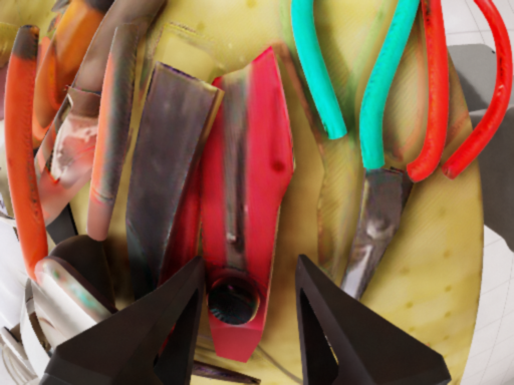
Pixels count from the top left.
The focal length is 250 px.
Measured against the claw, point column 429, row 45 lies right.
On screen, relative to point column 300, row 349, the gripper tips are higher.
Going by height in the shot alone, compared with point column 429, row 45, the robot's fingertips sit lower.
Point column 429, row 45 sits 75 millimeters from the camera.
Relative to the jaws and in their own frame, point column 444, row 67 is 80 millimeters to the right, 91 millimeters up and 8 millimeters forward.
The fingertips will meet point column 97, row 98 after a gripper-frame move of 71 millimeters to the left, 75 millimeters up and 22 millimeters forward.
